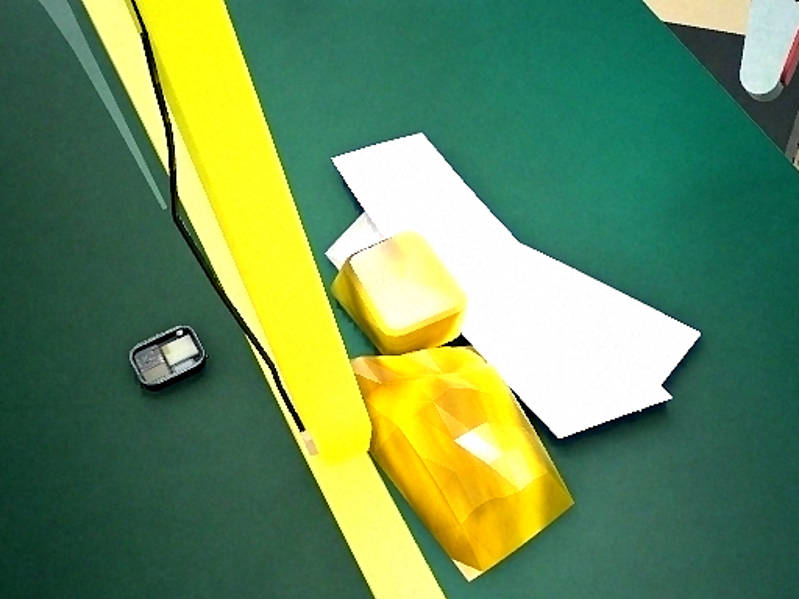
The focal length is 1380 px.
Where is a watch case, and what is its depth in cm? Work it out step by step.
Pixel: (161, 367)
Endpoints: (135, 373), (200, 343)
Size in the image = √((200 - 135)² + (373 - 343)²) = 72 px
Physical size ≈ 4.4 cm
Distance from the camera = focal length × physical size / size in the image = 1380 × 4.4 / 72 = 84.3 cm
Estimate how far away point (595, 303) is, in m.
0.875
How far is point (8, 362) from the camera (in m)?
0.904
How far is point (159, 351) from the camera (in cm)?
88.6
